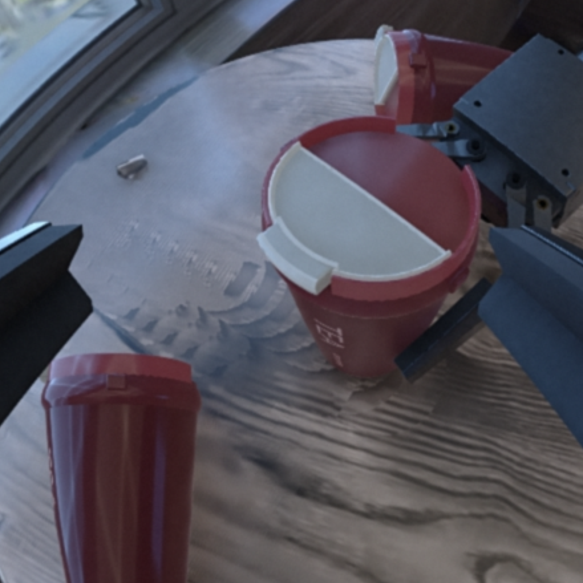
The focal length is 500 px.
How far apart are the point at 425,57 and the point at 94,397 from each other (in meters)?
0.275

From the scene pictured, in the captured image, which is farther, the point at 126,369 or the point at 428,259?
the point at 126,369

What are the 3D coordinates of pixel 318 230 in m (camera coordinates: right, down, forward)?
(0.010, -0.022, 0.182)

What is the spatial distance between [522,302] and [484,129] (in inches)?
7.40

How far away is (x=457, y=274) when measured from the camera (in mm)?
177

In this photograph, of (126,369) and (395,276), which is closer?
(395,276)

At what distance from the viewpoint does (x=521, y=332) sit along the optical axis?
0.084 meters

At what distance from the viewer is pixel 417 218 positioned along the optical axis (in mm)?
185

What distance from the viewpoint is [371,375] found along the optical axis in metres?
0.281

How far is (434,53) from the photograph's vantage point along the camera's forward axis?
11.81 inches

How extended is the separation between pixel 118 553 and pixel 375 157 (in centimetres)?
20.7

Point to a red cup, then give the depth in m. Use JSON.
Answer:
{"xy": [105, 553], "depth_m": 0.198}

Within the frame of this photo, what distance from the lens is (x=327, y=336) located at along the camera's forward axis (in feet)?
0.752

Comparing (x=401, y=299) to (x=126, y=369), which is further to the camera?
(x=126, y=369)

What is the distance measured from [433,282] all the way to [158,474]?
15.0 cm

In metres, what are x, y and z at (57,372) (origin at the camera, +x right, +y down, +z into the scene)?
(-0.115, 0.038, 0.227)

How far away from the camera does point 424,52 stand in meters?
0.297

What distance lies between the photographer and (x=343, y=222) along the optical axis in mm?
183
